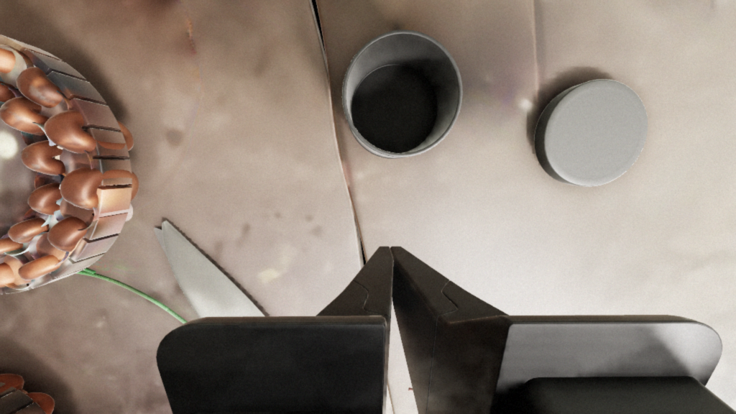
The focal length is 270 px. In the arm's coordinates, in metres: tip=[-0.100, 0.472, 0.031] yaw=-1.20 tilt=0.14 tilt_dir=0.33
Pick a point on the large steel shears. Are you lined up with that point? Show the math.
Large steel shears: at (208, 280)
Spot straight below the gripper: (377, 215)
Error right in the picture ≈ -0.118 m
Error up in the picture ≈ -0.046 m
Picture right, in the arm's axes = (cos(yaw), sin(yaw)) = (cos(-1.20), sin(-1.20)) = (0.362, -0.932)
Picture up, in the arm's axes = (-sin(yaw), cos(yaw)) = (0.932, 0.362)
Move = error right × picture right + error up × picture up = -0.118 × (0.362, -0.932) + (-0.046) × (0.932, 0.362) = (-0.086, 0.093) m
Goal = tip + move = (-0.100, 0.472) + (-0.086, 0.093) = (-0.186, 0.565) m
Length of the move = √((-0.086)² + 0.093²) = 0.127 m
Lined up (within 0.02 m)? 0.127 ≥ 0.02, so no
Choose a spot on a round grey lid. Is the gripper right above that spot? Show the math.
Round grey lid: at (594, 126)
Spot straight below the gripper: (377, 215)
Error right in the picture ≈ 0.131 m
Error up in the picture ≈ 0.058 m
Picture right, in the arm's axes = (cos(yaw), sin(yaw)) = (cos(-1.20), sin(-1.20)) = (0.362, -0.932)
Picture up, in the arm's axes = (-sin(yaw), cos(yaw)) = (0.932, 0.362)
Move = error right × picture right + error up × picture up = 0.131 × (0.362, -0.932) + 0.058 × (0.932, 0.362) = (0.101, -0.101) m
Goal = tip + move = (-0.100, 0.472) + (0.101, -0.101) = (0.001, 0.371) m
Length of the move = √(0.101² + (-0.101)²) = 0.143 m
Lined up (within 0.02 m)? 0.143 ≥ 0.02, so no
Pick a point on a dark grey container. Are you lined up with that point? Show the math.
Dark grey container: at (407, 89)
Spot straight below the gripper: (377, 215)
Error right in the picture ≈ 0.018 m
Error up in the picture ≈ 0.080 m
Picture right, in the arm's axes = (cos(yaw), sin(yaw)) = (cos(-1.20), sin(-1.20)) = (0.362, -0.932)
Picture up, in the arm's axes = (-sin(yaw), cos(yaw)) = (0.932, 0.362)
Move = error right × picture right + error up × picture up = 0.018 × (0.362, -0.932) + 0.080 × (0.932, 0.362) = (0.081, 0.012) m
Goal = tip + move = (-0.100, 0.472) + (0.081, 0.012) = (-0.019, 0.484) m
Length of the move = √(0.081² + 0.012²) = 0.082 m
Lined up (within 0.02 m)? 0.082 ≥ 0.02, so no
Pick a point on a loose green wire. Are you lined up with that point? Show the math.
Loose green wire: at (174, 313)
Spot straight below the gripper: (377, 215)
Error right in the picture ≈ -0.146 m
Error up in the picture ≈ -0.073 m
Picture right, in the arm's axes = (cos(yaw), sin(yaw)) = (cos(-1.20), sin(-1.20)) = (0.362, -0.932)
Picture up, in the arm's axes = (-sin(yaw), cos(yaw)) = (0.932, 0.362)
Move = error right × picture right + error up × picture up = -0.146 × (0.362, -0.932) + (-0.073) × (0.932, 0.362) = (-0.121, 0.110) m
Goal = tip + move = (-0.100, 0.472) + (-0.121, 0.110) = (-0.221, 0.582) m
Length of the move = √((-0.121)² + 0.110²) = 0.164 m
Lined up (within 0.02 m)? 0.164 ≥ 0.02, so no
